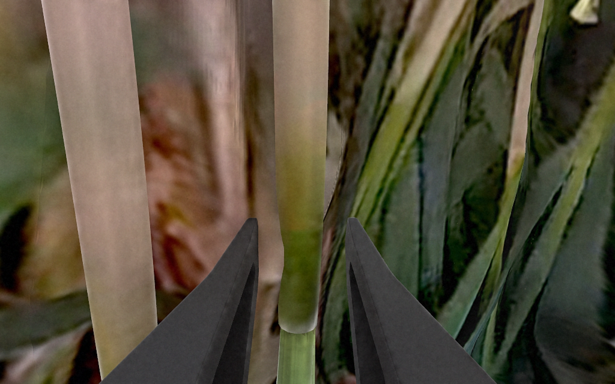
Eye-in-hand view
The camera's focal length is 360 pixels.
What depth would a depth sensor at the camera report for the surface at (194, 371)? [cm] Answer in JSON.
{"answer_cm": 6.7}
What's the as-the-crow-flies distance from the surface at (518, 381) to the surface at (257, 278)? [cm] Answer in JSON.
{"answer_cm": 23.4}
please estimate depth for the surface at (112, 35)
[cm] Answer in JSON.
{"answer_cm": 8.7}
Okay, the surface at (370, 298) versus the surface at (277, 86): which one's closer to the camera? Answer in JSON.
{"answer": "surface at (370, 298)"}
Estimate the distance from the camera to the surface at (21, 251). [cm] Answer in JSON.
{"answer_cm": 11.0}
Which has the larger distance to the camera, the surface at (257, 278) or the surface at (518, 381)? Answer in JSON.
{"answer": "surface at (518, 381)"}
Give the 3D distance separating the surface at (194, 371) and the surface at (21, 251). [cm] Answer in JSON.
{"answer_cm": 8.0}
